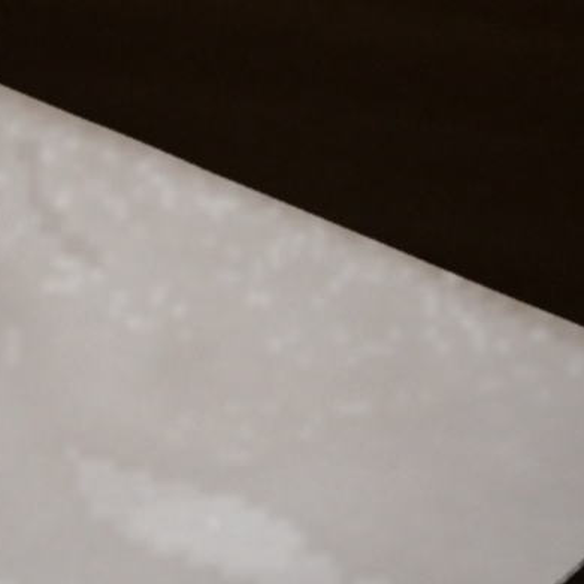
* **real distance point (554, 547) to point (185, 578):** 5.3 centimeters
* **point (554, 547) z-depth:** 45.8 centimeters
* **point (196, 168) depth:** 54.7 centimeters
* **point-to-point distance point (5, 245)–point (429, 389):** 8.3 centimeters
